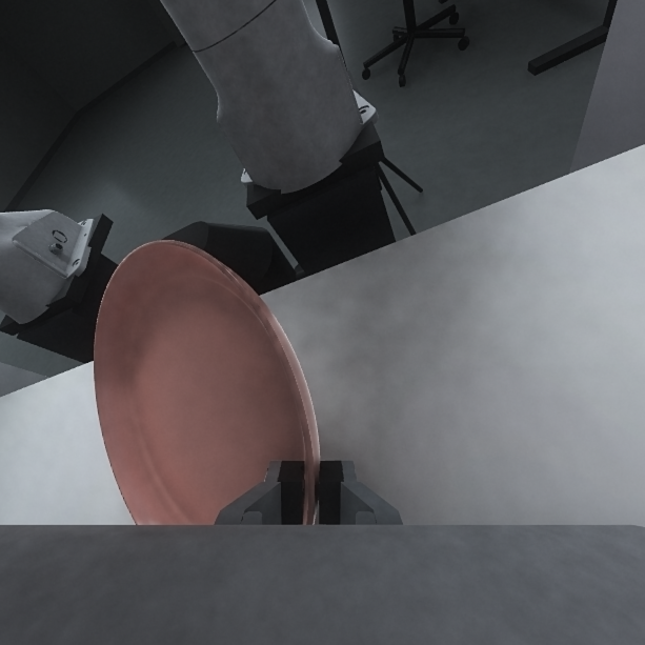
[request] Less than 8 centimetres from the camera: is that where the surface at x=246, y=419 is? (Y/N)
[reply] N
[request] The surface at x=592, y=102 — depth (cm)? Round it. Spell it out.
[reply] Thirty-five centimetres
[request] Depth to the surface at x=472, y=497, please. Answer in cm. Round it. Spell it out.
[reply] Seventeen centimetres
